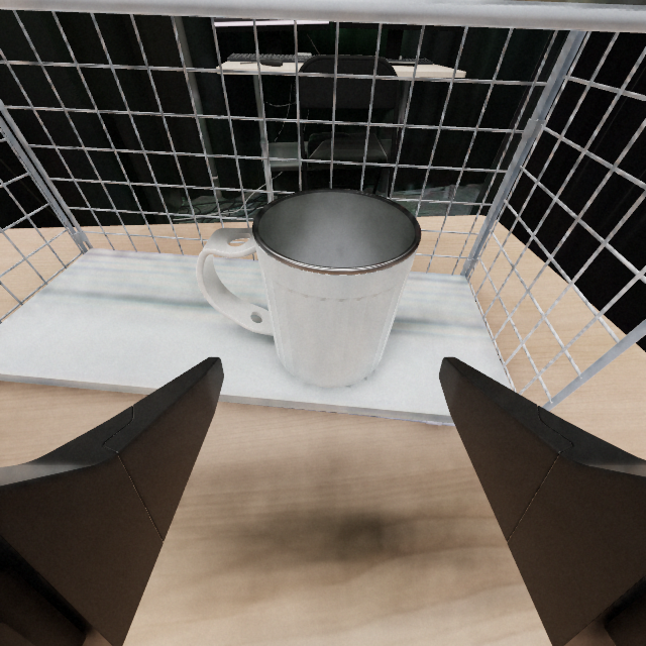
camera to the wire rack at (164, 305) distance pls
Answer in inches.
9.7 in
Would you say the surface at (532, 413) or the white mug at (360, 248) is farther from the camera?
the white mug at (360, 248)
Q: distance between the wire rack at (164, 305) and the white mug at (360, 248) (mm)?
174 mm
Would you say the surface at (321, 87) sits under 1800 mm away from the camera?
yes
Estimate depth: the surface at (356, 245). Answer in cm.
19.5 cm
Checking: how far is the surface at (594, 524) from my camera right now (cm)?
5.6 cm
